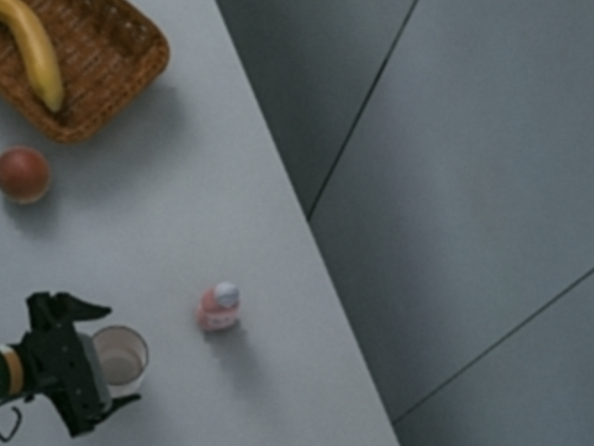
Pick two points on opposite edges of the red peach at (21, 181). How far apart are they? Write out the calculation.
Physical size ≈ 6.7 cm
Endpoints: (21, 146), (21, 202)
Size in pixels = 202 - 146 = 56 px
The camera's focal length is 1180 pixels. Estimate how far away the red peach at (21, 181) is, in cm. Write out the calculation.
Depth = focal length × physical size / size in pixels = 1180 × 6.7 / 56 = 141.2 cm
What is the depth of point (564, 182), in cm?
108.9
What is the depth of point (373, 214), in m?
1.680
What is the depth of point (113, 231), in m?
1.456
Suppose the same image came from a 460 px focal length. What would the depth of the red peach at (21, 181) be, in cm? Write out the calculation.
Depth = focal length × physical size / size in pixels = 460 × 6.7 / 56 = 55.0 cm
